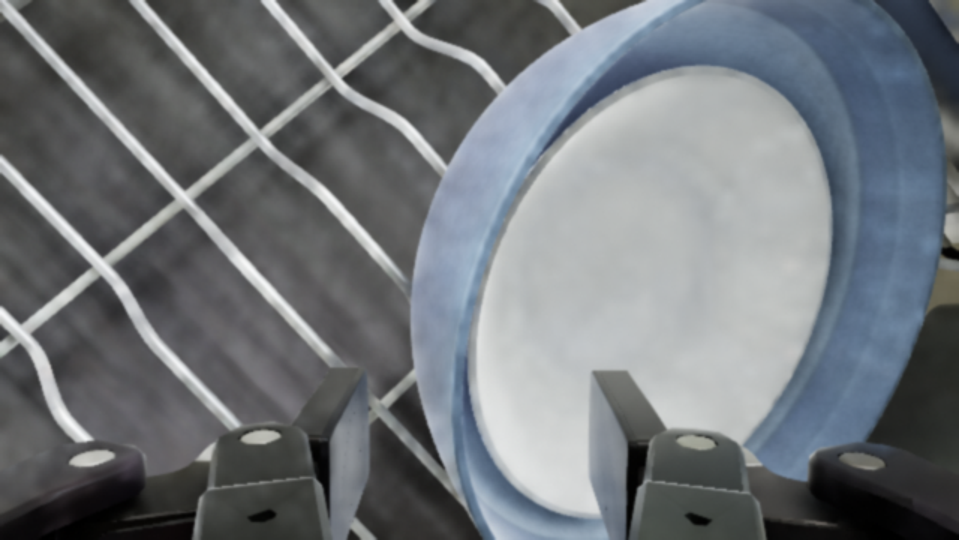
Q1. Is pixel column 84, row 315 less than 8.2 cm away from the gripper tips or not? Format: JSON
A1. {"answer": false}

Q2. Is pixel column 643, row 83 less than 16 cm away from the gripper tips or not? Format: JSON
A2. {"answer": true}

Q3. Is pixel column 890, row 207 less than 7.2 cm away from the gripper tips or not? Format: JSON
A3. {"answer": false}

